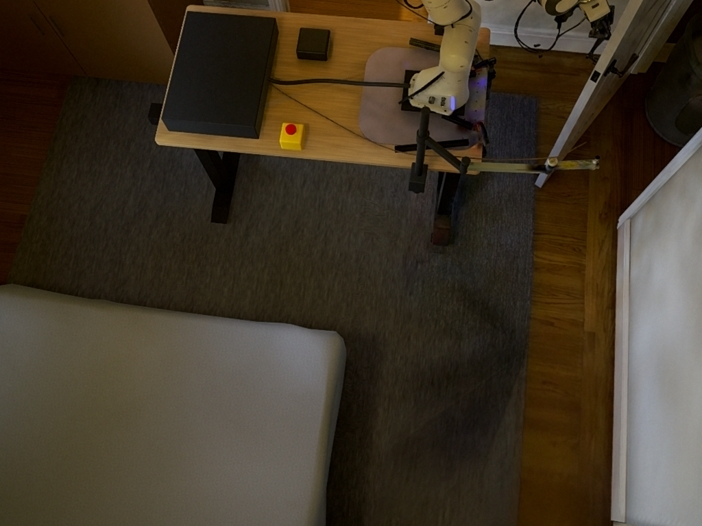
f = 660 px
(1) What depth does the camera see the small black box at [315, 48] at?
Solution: 2.50 m
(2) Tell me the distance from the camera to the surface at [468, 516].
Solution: 2.71 m
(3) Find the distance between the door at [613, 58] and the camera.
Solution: 2.26 m
